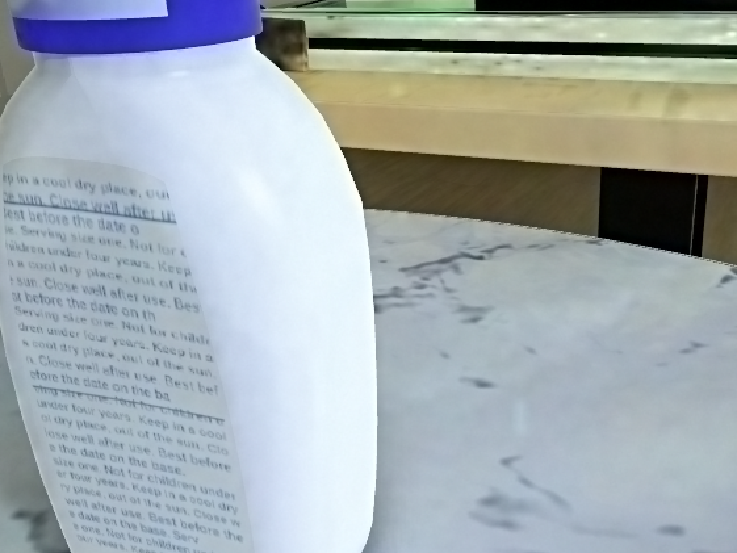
**Question:** Let me know the depth of the blue capped bottle at x=172, y=189.
A. 11.7cm
B. 23.7cm
**Answer:** A

**Question:** Let me know the depth of the spot at x=269, y=375.
A. 7.2cm
B. 4.0cm
C. 2.2cm
D. 13.0cm
**Answer:** D

**Question:** Let me know the depth of the spot at x=333, y=543.
A. 15.5cm
B. 23.9cm
**Answer:** A

**Question:** Let me know the depth of the spot at x=702, y=420.
A. 11.8cm
B. 37.9cm
C. 21.1cm
**Answer:** C

**Question:** Let me know the depth of the spot at x=26, y=318.
A. 5.7cm
B. 14.2cm
C. 3.6cm
D. 9.0cm
**Answer:** B

